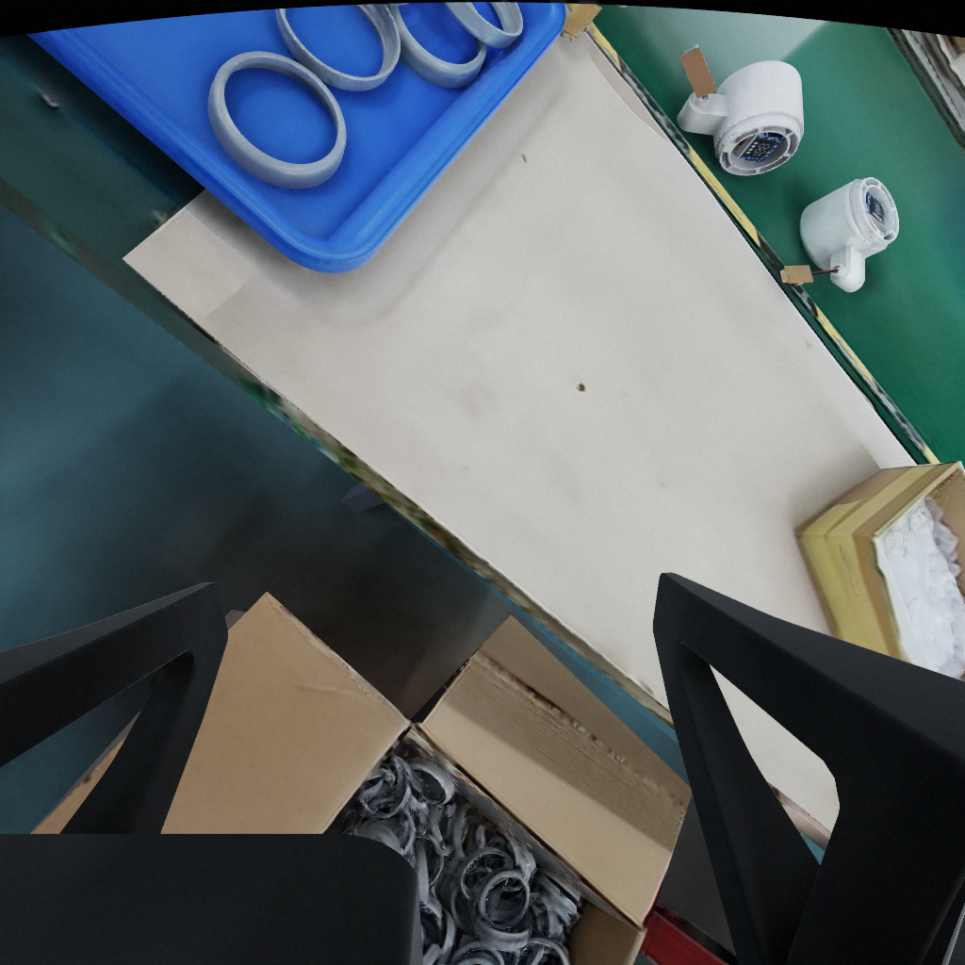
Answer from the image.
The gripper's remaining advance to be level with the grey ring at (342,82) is 24.5 centimeters.
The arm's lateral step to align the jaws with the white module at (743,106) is 18.5 centimeters to the right.
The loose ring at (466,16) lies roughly 33.0 centimeters from the fingertips.
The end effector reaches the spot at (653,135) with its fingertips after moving 12.5 centimeters to the right, 11.2 centimeters up and 37.9 centimeters forward.
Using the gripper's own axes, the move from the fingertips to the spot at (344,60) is 5.9 centimeters to the left, 13.6 centimeters up and 26.3 centimeters forward.
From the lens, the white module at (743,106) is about 42.2 centimeters away.
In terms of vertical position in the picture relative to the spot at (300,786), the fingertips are further up.
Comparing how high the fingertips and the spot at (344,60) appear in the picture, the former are lower.
